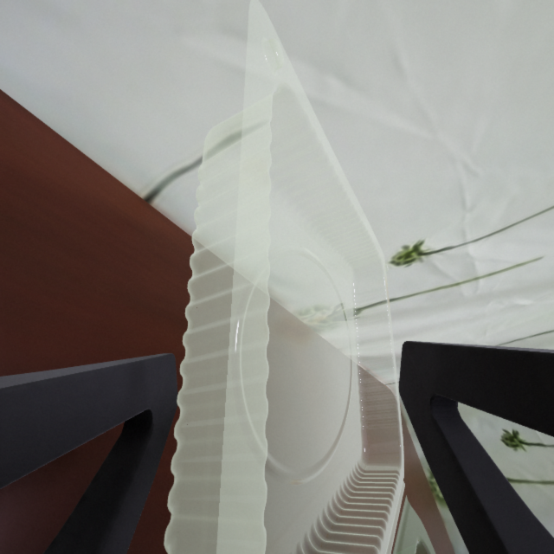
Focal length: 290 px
the clear plastic box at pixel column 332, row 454 sideways correction - Right by 2.7 cm.
the spot at pixel column 7, row 346 ahead of fingertips along the gripper's axis - 1.9 cm.
Own-frame vertical gripper shift toward the clear plastic box - Down.
